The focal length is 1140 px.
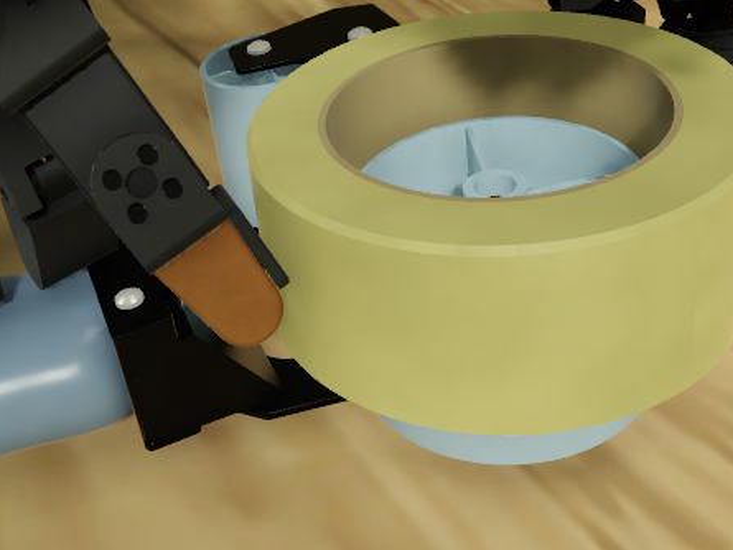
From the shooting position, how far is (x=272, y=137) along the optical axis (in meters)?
0.259

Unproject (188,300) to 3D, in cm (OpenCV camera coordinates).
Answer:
(-3.6, 0.5, 23.2)

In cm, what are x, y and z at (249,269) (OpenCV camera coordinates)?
(-2.4, -0.1, 23.4)

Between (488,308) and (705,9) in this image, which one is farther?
(705,9)

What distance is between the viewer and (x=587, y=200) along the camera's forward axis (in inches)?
8.90

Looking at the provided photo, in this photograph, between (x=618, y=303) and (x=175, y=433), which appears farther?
(x=175, y=433)

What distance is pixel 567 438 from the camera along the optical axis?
0.271 metres

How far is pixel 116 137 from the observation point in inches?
8.40

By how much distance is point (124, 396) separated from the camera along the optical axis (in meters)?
0.288

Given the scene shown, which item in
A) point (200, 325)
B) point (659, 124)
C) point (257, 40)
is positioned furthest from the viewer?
point (257, 40)

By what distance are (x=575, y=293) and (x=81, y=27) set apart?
10.4cm

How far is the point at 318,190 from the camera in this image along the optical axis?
0.238 meters

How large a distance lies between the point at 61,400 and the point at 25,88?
0.103 meters

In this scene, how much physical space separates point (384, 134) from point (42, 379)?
4.21 inches

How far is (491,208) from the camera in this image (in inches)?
8.92

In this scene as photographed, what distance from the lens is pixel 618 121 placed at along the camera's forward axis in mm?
287

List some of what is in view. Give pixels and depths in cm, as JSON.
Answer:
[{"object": "yellow tape roll", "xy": [358, 295], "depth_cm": 23.3}]
